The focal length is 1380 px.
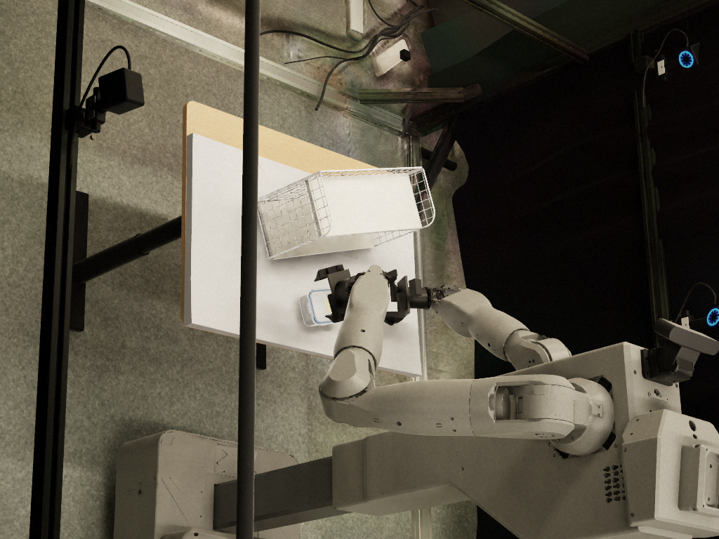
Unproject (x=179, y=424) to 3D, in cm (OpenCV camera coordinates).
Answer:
(-52.2, 45.0, 398.3)

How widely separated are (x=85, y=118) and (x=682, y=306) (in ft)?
6.63

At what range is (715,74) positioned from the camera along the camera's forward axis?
4131mm

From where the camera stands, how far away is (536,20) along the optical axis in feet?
14.47

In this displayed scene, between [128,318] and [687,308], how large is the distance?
162.6cm

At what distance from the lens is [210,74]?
4.44m

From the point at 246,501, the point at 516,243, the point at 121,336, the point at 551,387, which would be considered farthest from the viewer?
the point at 516,243

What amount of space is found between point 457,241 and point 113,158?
1.53 metres

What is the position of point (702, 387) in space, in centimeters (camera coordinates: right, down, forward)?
(97.6, 33.4, 391.1)

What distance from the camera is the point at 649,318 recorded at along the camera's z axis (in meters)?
4.12

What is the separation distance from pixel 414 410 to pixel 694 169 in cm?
171.0

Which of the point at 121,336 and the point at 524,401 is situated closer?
the point at 524,401

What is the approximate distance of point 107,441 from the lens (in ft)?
12.45

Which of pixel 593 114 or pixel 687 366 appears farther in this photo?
pixel 593 114

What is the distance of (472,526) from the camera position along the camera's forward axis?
15.639 feet

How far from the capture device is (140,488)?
360.5cm

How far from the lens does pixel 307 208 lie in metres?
3.63

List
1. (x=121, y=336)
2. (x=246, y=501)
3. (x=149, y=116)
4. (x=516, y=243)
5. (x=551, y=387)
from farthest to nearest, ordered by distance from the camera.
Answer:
(x=516, y=243)
(x=149, y=116)
(x=121, y=336)
(x=551, y=387)
(x=246, y=501)

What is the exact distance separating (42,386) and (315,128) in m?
2.36

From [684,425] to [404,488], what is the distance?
710 millimetres

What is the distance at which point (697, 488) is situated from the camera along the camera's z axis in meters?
2.61

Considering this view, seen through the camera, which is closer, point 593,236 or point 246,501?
point 246,501

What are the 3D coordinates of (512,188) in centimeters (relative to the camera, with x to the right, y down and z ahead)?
(51.4, -27.3, 463.1)
